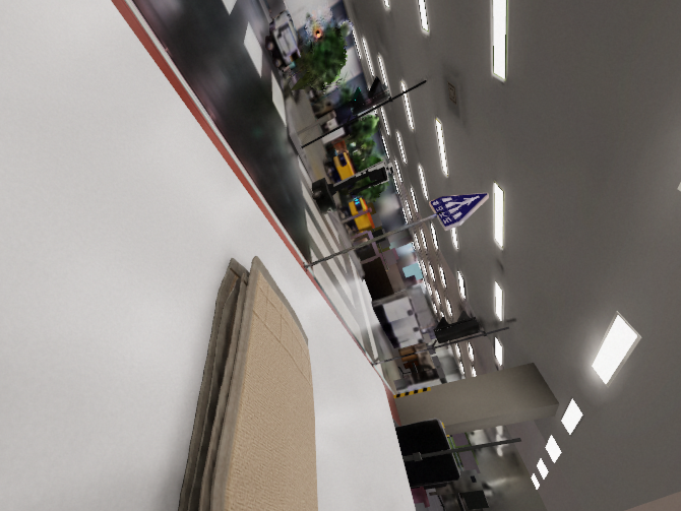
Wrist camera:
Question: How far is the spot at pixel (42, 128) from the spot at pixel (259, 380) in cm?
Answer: 21

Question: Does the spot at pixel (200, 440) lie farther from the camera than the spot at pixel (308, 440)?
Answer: Nope.

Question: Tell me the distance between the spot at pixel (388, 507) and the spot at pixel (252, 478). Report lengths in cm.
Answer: 48

